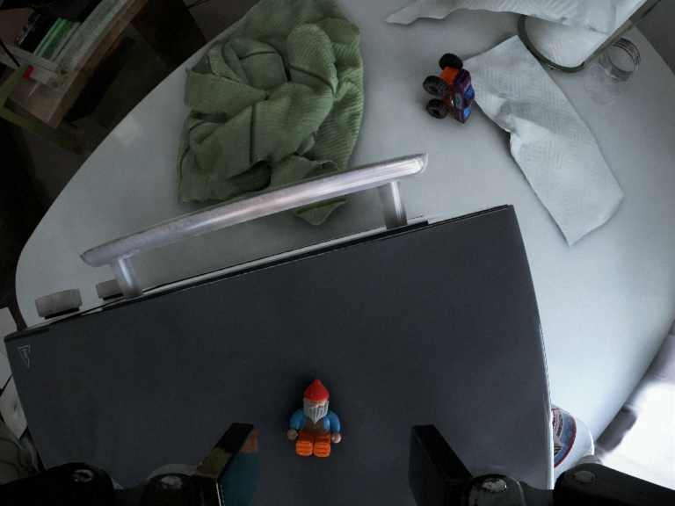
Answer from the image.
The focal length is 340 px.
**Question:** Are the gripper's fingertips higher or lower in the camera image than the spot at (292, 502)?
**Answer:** Higher

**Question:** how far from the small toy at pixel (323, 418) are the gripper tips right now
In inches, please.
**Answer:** 2.1 in

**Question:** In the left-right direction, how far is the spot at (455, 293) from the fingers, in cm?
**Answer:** Right 5.9 cm

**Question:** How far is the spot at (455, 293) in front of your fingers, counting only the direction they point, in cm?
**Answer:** 6.0 cm

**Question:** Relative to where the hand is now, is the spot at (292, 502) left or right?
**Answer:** Left

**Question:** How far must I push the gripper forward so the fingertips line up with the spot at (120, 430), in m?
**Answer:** 0.061 m

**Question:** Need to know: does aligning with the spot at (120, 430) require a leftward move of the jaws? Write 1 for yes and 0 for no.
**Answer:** 1

